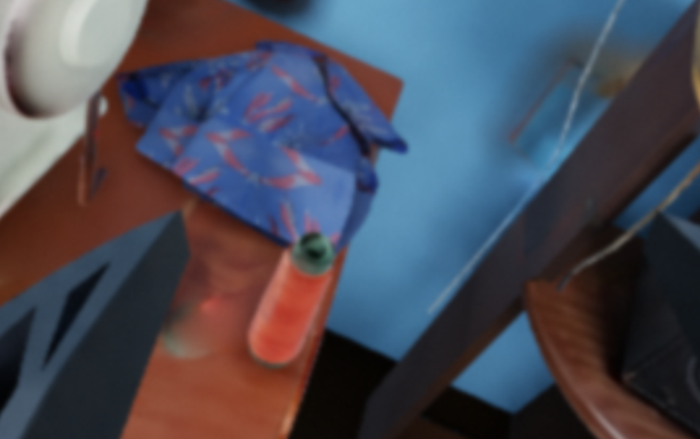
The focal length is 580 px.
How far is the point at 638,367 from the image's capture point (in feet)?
1.805

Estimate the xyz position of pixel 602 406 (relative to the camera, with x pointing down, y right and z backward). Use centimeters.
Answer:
(15.1, 21.8, -54.5)

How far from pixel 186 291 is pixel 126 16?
0.208 m

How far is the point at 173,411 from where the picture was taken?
1.229 feet

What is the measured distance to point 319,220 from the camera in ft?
1.527

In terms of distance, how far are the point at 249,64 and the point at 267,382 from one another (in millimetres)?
298

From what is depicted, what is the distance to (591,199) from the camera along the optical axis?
0.543 meters

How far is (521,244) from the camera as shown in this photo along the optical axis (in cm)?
68.3

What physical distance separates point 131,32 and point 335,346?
99.3 centimetres

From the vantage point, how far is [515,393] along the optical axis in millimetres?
1204

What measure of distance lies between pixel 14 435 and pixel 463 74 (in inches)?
27.30

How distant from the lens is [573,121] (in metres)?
0.715

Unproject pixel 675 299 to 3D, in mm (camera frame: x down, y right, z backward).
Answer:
(13, 58, -108)

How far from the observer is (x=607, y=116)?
573 millimetres
